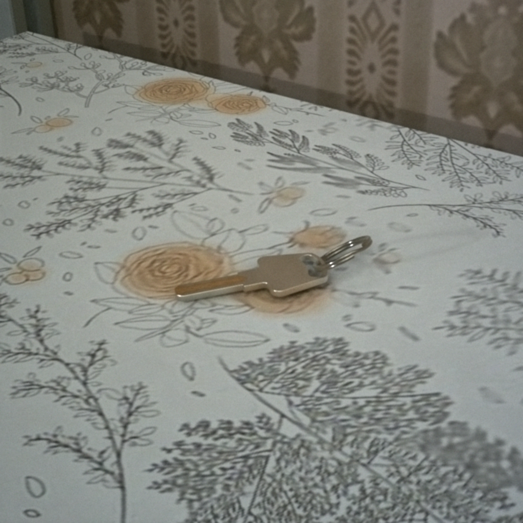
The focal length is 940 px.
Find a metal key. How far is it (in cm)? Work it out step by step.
Position in the image: (284, 277)
Endpoints: (175, 296), (348, 260)
Apparent span = sqrt((348 - 175)^2 + (296 - 260)^2) = 177 px
True span ≈ 5.9 cm
Depth = focal length * true span / apparent span = 940 * 5.9 / 177 = 31.3 cm
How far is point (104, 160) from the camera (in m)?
0.421
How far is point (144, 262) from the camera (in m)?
0.341
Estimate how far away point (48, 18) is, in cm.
63.7
